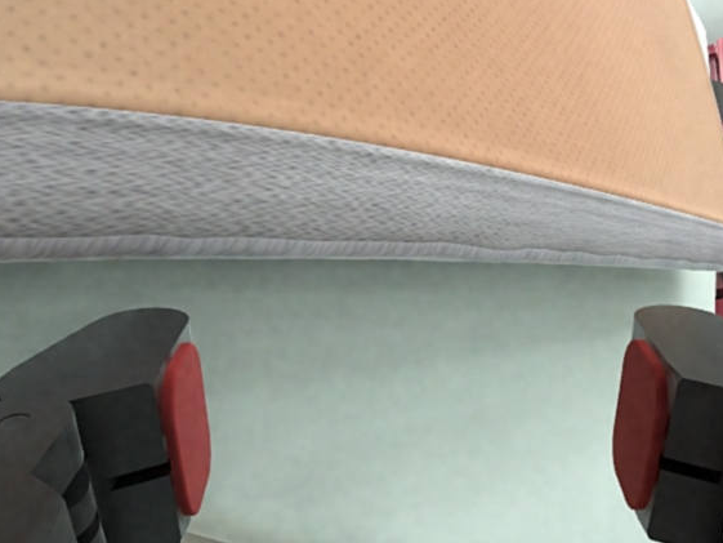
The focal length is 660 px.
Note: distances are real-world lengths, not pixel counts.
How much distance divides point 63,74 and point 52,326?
0.295 ft

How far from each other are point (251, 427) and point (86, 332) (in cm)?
10.3

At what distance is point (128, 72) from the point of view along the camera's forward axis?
14.5 centimetres

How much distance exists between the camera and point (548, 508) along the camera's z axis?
13.28 inches

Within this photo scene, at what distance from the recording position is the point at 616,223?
30.1cm

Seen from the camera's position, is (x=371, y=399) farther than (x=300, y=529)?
Yes

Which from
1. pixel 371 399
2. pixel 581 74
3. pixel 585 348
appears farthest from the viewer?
pixel 585 348

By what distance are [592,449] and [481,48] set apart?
255 millimetres

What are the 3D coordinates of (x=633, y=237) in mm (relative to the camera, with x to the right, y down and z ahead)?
(139, -19, 316)

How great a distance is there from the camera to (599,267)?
416 mm

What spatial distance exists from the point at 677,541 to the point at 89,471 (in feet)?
0.387

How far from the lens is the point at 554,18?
29.6 cm

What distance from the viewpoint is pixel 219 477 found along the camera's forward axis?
220 mm

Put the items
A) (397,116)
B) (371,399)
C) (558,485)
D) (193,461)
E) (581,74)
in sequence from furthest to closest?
(558,485) → (581,74) → (371,399) → (397,116) → (193,461)

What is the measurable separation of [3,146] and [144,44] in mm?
44

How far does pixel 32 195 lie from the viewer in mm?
129

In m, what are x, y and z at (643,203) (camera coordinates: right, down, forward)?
(0.148, -0.038, 0.322)

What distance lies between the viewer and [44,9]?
0.132 meters

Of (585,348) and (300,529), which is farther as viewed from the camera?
(585,348)

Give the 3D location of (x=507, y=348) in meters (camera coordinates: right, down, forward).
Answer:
(0.076, 0.040, 0.335)

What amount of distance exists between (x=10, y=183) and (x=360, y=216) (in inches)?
3.95

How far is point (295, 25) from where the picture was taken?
18.3 centimetres

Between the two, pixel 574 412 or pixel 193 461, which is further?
pixel 574 412
